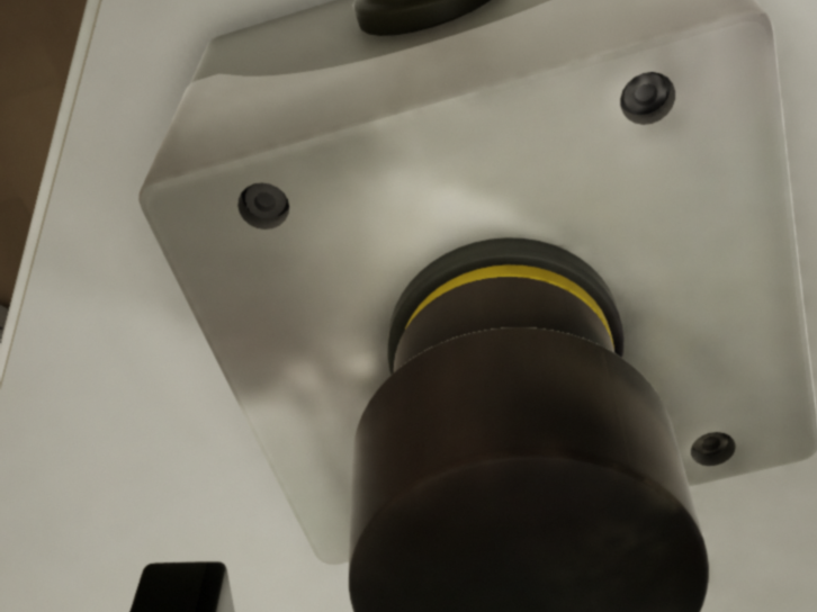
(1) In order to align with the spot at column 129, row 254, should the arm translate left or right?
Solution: left
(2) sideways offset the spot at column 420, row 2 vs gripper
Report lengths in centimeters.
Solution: left 1.4 cm
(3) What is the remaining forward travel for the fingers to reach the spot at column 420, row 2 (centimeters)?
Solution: roughly 7.3 cm
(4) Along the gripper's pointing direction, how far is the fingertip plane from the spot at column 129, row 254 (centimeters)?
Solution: roughly 10.0 cm
